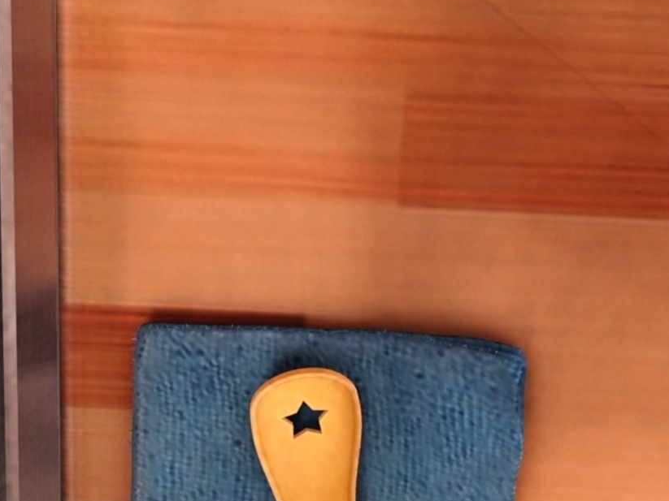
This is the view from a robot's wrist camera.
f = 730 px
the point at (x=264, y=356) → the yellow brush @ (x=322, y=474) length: 3.4 centimetres.
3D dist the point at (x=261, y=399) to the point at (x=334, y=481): 3.2 centimetres.
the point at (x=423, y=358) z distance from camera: 18.8 centimetres.
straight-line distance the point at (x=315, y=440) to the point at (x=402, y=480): 2.7 centimetres.
